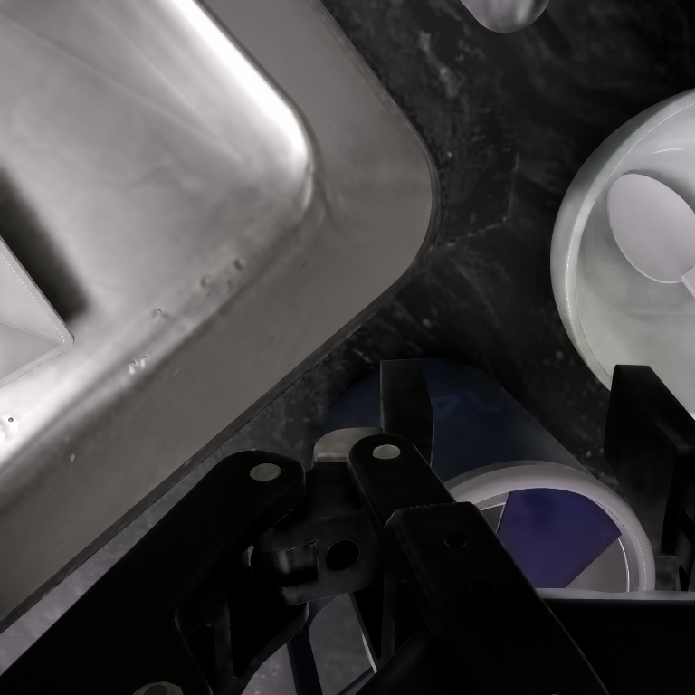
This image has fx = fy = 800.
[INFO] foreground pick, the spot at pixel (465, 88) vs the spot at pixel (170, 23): spot at pixel (465, 88)
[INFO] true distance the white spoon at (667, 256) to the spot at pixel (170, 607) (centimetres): 26.2
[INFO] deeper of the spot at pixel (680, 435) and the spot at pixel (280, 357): spot at pixel (280, 357)
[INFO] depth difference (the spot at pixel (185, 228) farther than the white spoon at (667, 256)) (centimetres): 12.1
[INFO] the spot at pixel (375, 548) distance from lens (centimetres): 12.4
